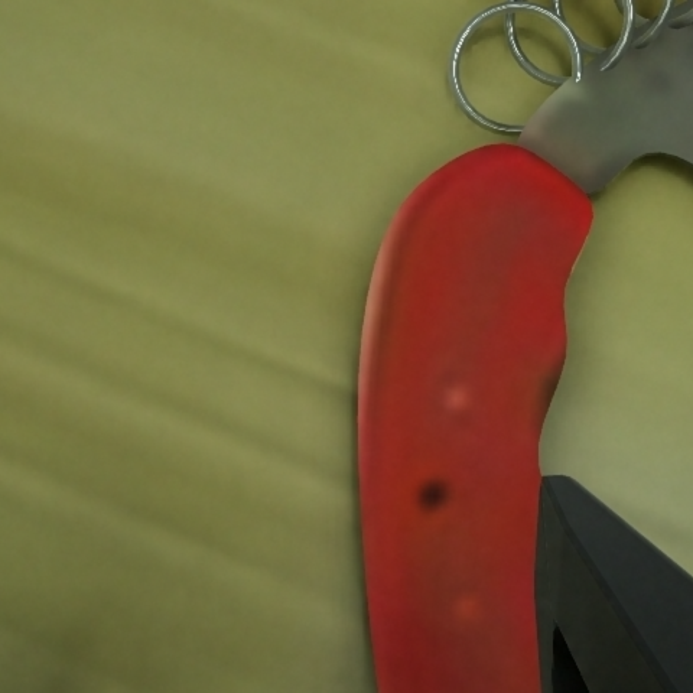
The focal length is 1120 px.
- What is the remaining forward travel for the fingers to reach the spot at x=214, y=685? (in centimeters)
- roughly 4.1 centimetres
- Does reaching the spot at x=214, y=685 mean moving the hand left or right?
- left
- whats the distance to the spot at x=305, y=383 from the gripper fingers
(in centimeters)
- roughly 8.1 centimetres
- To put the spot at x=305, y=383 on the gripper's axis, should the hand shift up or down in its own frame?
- down
